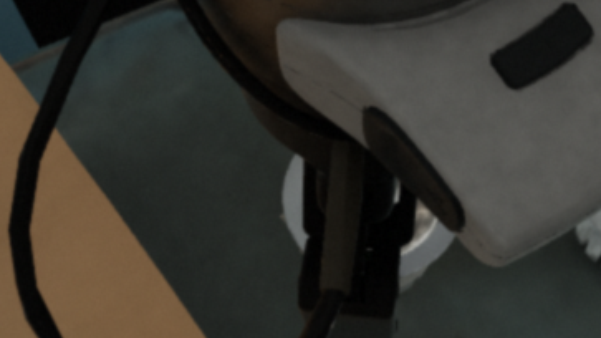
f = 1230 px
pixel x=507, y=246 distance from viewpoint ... 25.2 cm
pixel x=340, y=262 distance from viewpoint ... 28.3 cm
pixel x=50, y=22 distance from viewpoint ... 86.2 cm
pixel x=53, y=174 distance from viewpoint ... 42.3 cm
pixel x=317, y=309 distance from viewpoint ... 28.3 cm
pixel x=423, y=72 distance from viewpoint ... 25.3 cm
